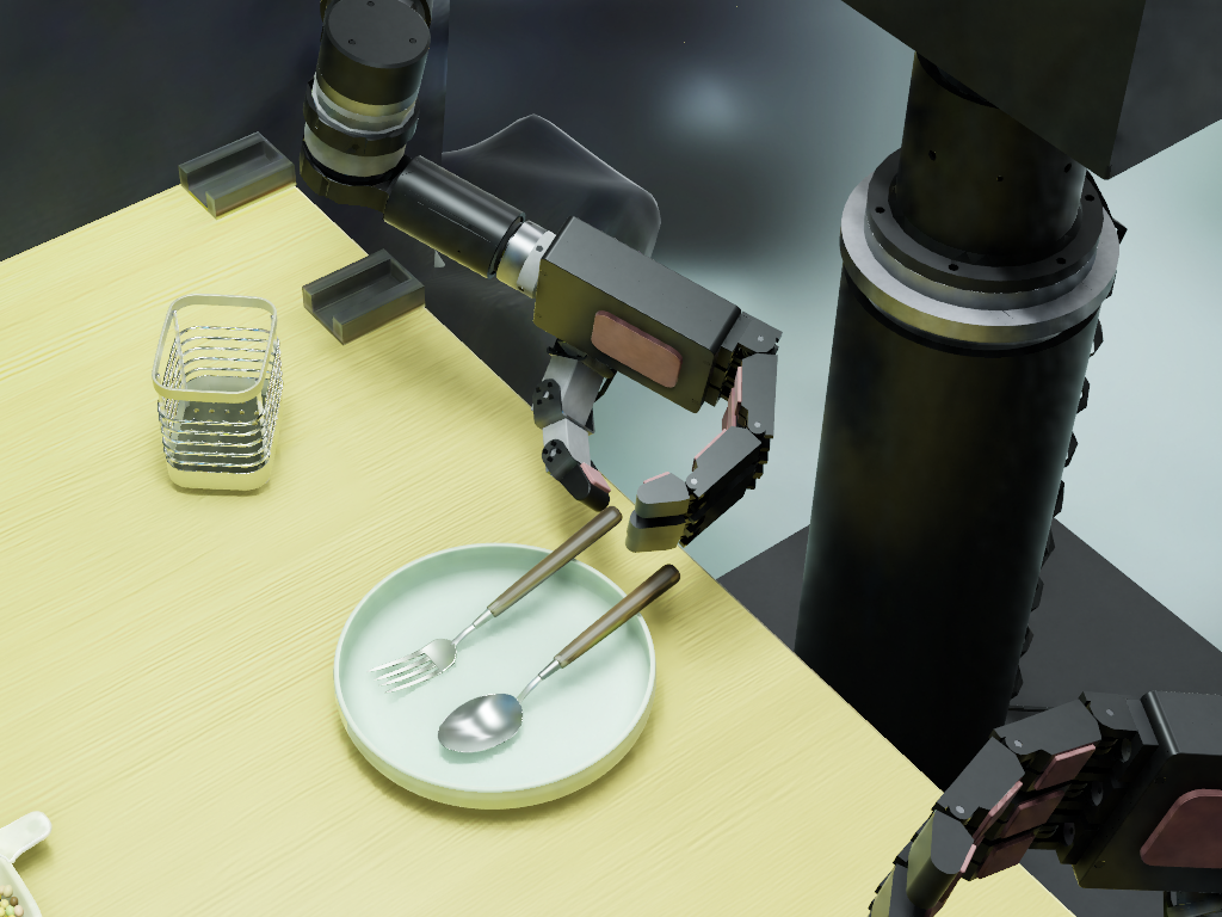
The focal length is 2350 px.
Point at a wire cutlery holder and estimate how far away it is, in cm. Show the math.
Pixel: (217, 429)
Endpoints: (217, 293), (217, 489)
Size in the image = 489 - 293 = 196 px
Physical size: about 13.9 cm
Depth = focal length * physical size / size in the image = 2350 * 13.9 / 196 = 166.7 cm
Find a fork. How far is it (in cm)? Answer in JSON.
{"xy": [603, 521], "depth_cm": 158.5}
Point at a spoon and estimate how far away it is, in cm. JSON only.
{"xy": [487, 713], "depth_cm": 153.0}
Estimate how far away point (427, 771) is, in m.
1.50
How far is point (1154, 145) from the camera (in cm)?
126.6
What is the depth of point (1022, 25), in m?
1.25
